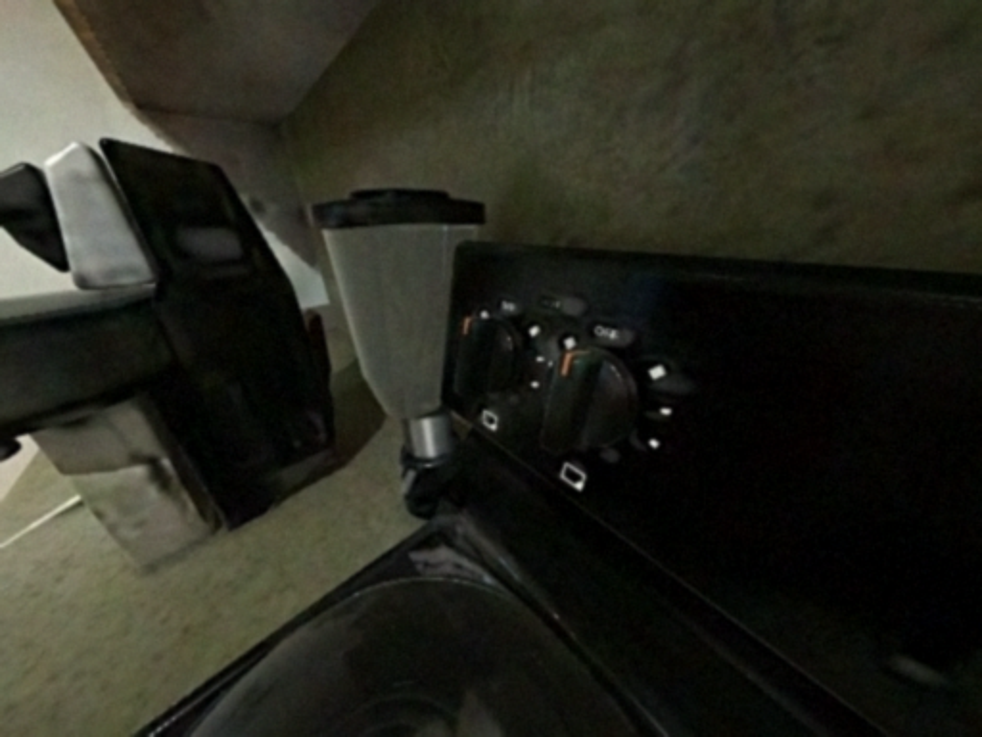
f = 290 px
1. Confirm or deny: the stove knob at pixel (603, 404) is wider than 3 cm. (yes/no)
Yes
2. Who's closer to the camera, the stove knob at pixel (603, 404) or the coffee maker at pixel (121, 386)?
The stove knob.
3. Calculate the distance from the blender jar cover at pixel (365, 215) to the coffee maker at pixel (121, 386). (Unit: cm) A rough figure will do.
Just about 26 cm.
